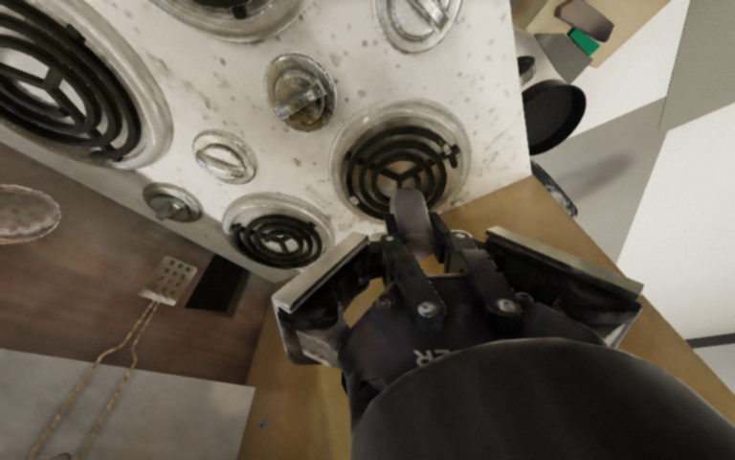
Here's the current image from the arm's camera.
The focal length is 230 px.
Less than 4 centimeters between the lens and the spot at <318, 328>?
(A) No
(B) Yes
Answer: A
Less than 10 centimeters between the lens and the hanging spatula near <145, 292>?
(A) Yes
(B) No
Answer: B
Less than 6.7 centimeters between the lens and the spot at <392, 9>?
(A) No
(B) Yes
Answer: A
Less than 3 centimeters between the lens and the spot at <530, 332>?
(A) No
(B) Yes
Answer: A
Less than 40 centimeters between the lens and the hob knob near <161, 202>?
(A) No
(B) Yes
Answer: B
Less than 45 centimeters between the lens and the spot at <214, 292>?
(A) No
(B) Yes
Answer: B
